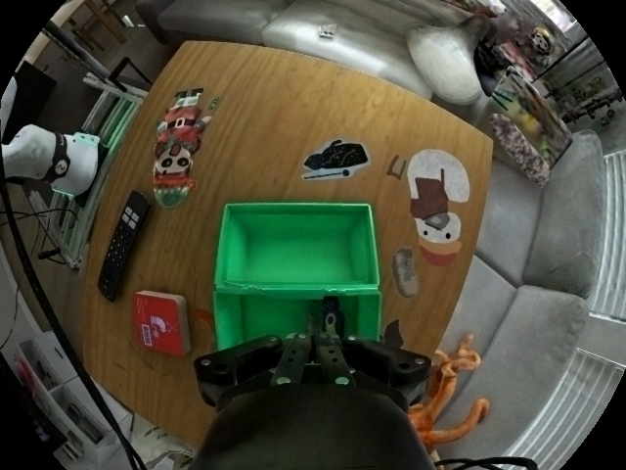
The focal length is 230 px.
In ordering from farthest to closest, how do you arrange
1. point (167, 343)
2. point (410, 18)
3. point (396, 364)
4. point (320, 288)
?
point (410, 18)
point (167, 343)
point (320, 288)
point (396, 364)

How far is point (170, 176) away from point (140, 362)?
262 mm

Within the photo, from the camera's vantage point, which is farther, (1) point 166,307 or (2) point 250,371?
(1) point 166,307

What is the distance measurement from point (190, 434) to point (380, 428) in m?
0.382

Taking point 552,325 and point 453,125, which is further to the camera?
point 552,325

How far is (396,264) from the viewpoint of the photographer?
244 mm

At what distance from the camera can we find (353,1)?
73.1cm

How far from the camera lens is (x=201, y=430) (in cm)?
23.4

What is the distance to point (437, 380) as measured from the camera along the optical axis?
2.226ft

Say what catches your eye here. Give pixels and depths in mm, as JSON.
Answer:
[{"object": "black remote control", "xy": [132, 217], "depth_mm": 228}, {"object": "red square block", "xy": [156, 331], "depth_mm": 217}, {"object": "white pillow", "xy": [458, 77], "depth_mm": 627}]

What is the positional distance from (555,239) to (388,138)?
1.052 meters

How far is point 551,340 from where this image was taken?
1.561 ft

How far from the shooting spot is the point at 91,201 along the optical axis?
1.354 ft

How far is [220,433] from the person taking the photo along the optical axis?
0.041 metres

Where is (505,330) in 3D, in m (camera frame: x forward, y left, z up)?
(0.707, -0.822, -0.408)

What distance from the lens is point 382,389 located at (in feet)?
0.280

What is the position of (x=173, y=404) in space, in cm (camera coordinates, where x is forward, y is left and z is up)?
(23.4, 20.2, -24.6)

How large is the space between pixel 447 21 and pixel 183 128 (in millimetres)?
1222
